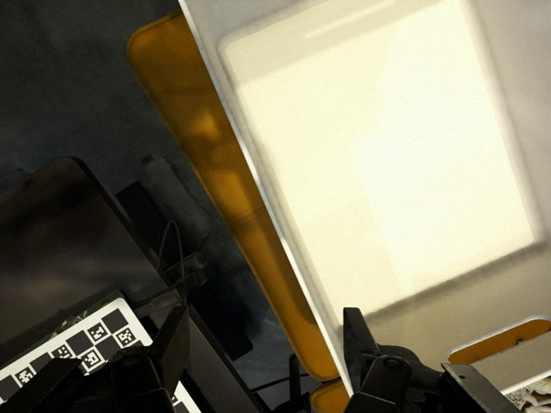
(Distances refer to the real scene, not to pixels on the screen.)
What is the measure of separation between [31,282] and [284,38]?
0.383m

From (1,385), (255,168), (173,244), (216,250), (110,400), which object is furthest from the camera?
(216,250)

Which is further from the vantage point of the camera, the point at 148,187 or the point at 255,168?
the point at 148,187

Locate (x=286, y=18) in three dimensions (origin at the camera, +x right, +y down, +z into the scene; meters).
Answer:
(0.011, -0.193, 0.408)

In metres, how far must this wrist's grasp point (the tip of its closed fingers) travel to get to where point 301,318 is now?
0.317

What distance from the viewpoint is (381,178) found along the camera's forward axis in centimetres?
44.3

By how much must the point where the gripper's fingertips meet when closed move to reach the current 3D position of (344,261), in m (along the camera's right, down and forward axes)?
(0.083, 0.011, 0.279)

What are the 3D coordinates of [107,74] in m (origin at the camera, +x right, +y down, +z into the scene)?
(-0.466, -0.366, 1.104)

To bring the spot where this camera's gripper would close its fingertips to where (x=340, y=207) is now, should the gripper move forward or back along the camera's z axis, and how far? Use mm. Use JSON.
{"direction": "forward", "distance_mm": 270}

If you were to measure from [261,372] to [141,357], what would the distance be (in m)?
1.243

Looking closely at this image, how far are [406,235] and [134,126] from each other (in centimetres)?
90.9

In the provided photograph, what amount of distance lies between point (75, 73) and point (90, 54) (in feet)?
0.224

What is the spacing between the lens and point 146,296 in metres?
0.453

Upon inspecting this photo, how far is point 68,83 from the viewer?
43.52 inches

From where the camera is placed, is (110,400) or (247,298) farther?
(247,298)

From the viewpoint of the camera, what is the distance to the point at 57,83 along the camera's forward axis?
1.104m

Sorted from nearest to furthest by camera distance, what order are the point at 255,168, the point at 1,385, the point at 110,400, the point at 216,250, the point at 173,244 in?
1. the point at 110,400
2. the point at 255,168
3. the point at 1,385
4. the point at 173,244
5. the point at 216,250

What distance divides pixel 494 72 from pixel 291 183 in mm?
246

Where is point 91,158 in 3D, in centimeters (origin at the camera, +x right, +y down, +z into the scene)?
(-52.8, -13.7, 114.2)

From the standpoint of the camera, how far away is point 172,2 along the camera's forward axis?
107.9 cm

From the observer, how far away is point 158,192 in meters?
1.164

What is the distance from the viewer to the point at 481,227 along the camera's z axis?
459 millimetres

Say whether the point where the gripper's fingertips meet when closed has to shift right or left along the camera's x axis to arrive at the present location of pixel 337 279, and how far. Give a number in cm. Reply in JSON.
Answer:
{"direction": "right", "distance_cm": 7.5}

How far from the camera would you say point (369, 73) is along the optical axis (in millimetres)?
425

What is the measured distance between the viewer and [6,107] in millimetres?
1111

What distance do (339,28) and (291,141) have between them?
12.7 centimetres

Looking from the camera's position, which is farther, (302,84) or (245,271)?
(245,271)
